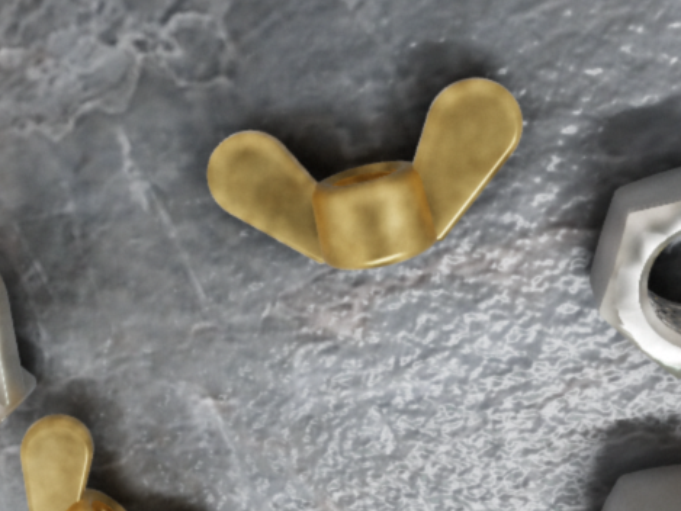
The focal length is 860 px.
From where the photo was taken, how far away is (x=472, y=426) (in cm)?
13.5

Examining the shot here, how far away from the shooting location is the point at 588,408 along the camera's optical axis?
13.1 cm

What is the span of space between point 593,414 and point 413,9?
0.211 feet

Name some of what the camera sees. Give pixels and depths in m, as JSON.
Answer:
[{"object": "brass wing nut", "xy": [267, 185], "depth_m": 0.114}]

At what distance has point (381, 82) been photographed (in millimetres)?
117

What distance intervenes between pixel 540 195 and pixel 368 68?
29mm

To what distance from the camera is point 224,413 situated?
0.461ft

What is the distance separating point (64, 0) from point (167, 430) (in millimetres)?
71

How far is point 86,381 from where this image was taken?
142 mm

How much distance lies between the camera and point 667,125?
11.5cm

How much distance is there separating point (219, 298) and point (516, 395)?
0.047 meters

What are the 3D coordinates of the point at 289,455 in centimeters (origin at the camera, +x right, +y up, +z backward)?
(-0.9, -3.3, -14.2)

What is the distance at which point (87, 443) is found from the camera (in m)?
0.138

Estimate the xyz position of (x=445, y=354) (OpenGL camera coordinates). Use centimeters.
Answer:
(1.5, -1.5, -13.1)

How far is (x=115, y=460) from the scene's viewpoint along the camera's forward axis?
0.147m
